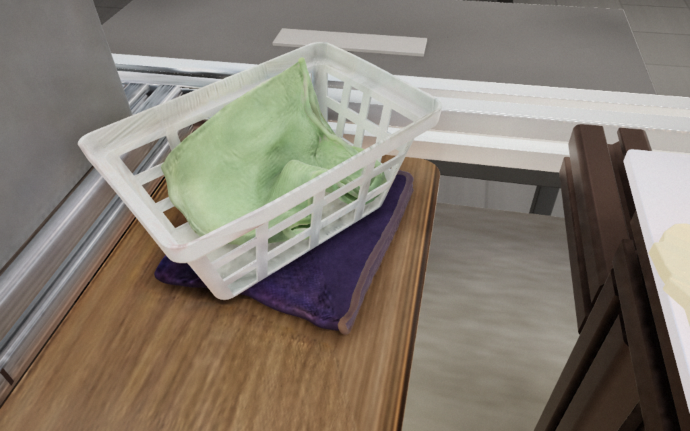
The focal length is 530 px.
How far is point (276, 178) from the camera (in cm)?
30.0
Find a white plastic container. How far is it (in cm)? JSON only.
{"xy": [131, 132], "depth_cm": 26.3}
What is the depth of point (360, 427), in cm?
22.0
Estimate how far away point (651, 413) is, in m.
0.16
